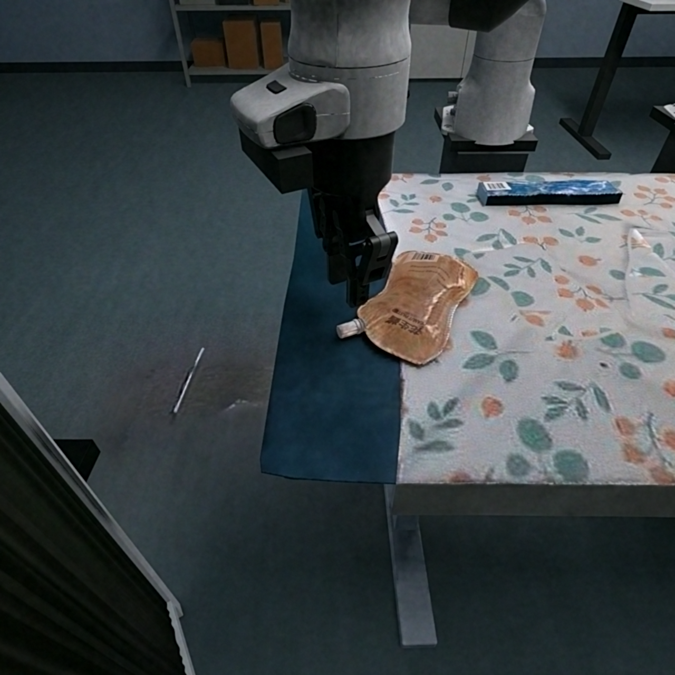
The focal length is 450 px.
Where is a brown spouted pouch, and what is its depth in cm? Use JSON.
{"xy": [420, 311], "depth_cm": 51.5}
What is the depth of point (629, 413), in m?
0.44
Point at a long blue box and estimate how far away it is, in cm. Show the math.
Position in the image: (526, 196)
Opposite edges: (477, 193), (622, 192)
Span in the image = sqrt((622 - 477)^2 + (193 - 192)^2) = 145 px
Physical span: about 22.9 cm
Distance = focal length * physical span / span in the image = 450 * 22.9 / 145 = 71.1 cm
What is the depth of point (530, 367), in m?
0.48
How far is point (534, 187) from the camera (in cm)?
74.2
